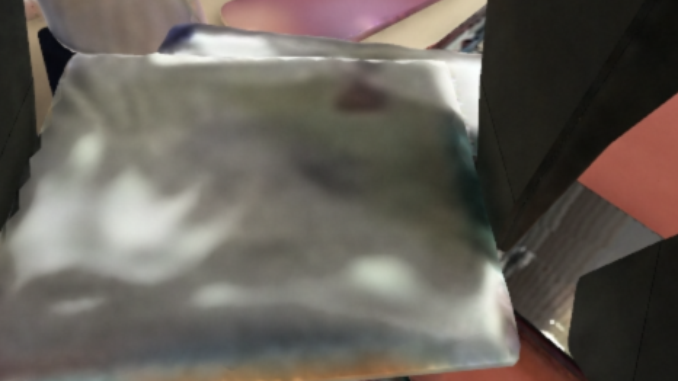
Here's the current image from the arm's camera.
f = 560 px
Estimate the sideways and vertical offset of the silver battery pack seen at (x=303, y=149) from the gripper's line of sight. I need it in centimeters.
0.7 centimeters right; 0.9 centimeters up
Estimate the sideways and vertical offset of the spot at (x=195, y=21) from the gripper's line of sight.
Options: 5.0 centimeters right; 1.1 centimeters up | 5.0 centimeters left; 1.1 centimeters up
5.0 centimeters left; 1.1 centimeters up
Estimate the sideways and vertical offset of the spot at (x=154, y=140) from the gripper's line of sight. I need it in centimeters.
1.8 centimeters left; 1.0 centimeters up
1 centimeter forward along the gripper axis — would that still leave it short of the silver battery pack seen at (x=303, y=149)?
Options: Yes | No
Yes
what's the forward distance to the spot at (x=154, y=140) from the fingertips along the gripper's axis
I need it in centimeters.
2.1 centimeters
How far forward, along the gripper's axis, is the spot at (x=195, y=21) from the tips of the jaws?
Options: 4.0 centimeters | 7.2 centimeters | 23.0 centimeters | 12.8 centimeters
23.0 centimeters
